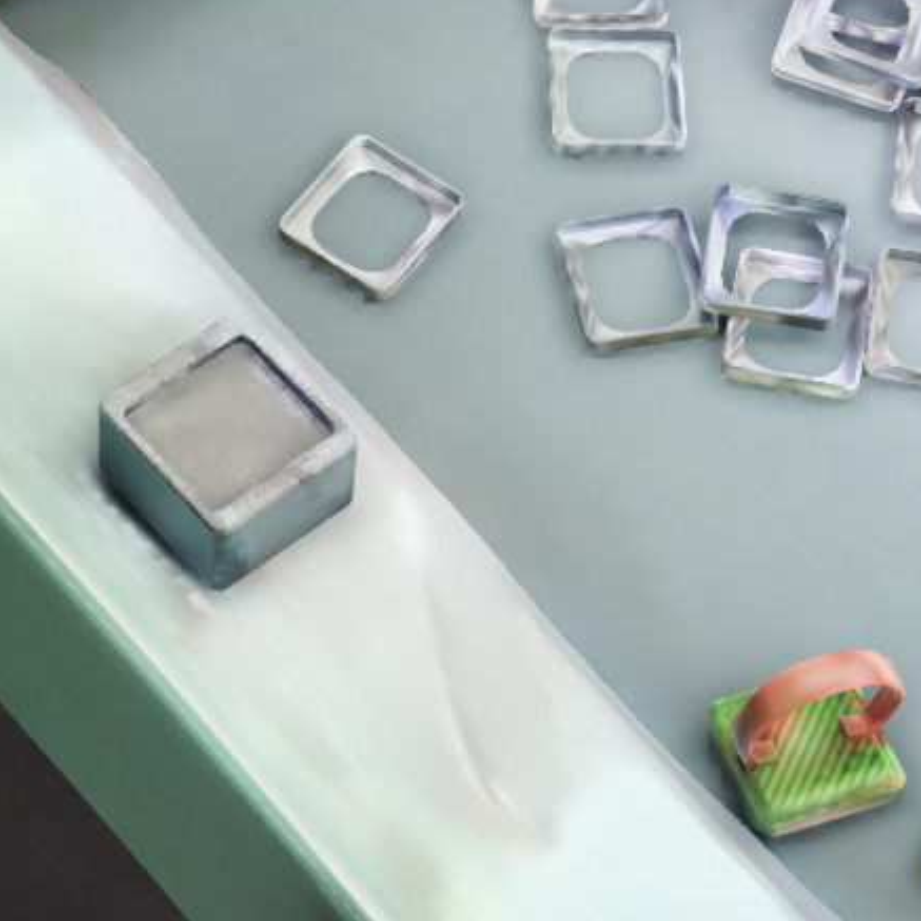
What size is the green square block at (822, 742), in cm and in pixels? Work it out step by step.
Actual size ≈ 5.0 cm
Edges: (731, 783), (895, 710)
Size in pixels = √((895 − 731)² + (783 − 710)²) = 180 px
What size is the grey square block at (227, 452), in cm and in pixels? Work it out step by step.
Actual size ≈ 6.6 cm
Edges: (149, 366), (304, 535)
Size in pixels = √((304 − 149)² + (535 − 366)²) = 229 px
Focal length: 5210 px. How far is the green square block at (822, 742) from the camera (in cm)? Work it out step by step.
Distance = focal length × actual size / size in pixels = 5210 × 5.0 / 180 = 144.7 cm
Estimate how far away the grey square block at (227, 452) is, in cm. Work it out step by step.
Distance = focal length × actual size / size in pixels = 5210 × 6.6 / 229 = 150.2 cm
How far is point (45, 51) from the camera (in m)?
1.613
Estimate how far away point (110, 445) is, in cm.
150.7
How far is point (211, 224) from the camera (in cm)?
157.8
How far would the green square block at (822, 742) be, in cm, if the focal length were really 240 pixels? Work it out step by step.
Distance = focal length × actual size / size in pixels = 240 × 5.0 / 180 = 6.7 cm
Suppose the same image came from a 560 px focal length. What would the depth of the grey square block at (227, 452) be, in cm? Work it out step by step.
Distance = focal length × actual size / size in pixels = 560 × 6.6 / 229 = 16.1 cm
